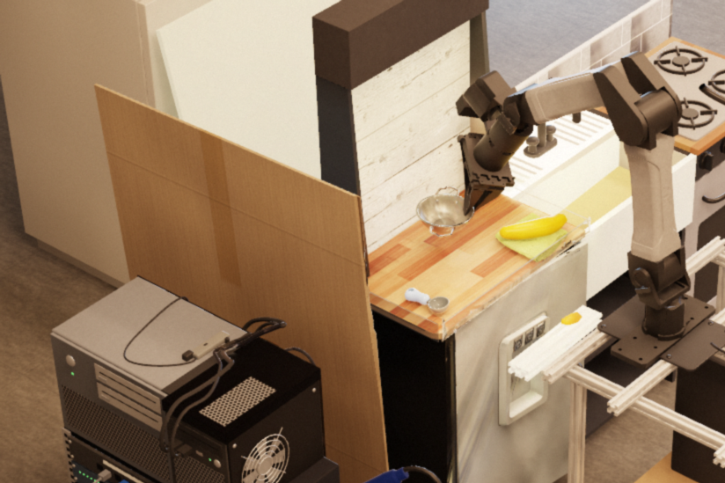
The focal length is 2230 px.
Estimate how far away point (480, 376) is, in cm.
372.9
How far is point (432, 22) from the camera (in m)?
3.566
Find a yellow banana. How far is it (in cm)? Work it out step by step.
Pixel: (530, 230)
Edges: (501, 236), (566, 221)
Size in pixels = sqrt((566 - 501)**2 + (236 - 221)**2) = 67 px
Actual size ~ 11.5 cm
Distance = focal length * actual size / size in pixels = 2230 * 11.5 / 67 = 382.8 cm
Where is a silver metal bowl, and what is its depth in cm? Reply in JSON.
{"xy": [448, 213], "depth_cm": 374.2}
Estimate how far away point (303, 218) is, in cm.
354.6
